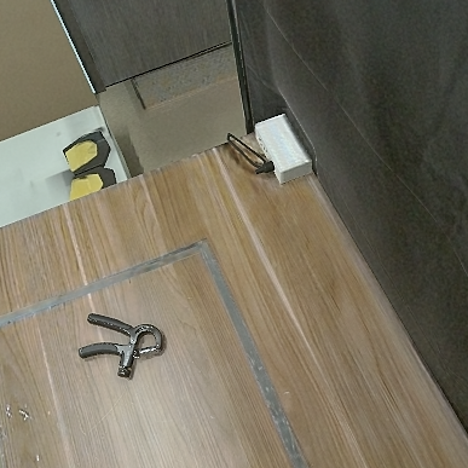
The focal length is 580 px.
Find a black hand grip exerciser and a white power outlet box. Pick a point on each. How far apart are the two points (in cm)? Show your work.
Black hand grip exerciser: pixel (114, 325), depth ≈ 107.7 cm
White power outlet box: pixel (294, 160), depth ≈ 118.7 cm
Gap across the image ≈ 46.8 cm
Depth gap = 118.7 - 107.7 = 11.0 cm
Total distance = √(gap across the image² + depth gap²) = √(46.8² + 11.0²) = 48.1 cm
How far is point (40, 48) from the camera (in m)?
2.236
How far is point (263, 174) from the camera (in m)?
1.234
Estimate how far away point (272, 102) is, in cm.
129.5
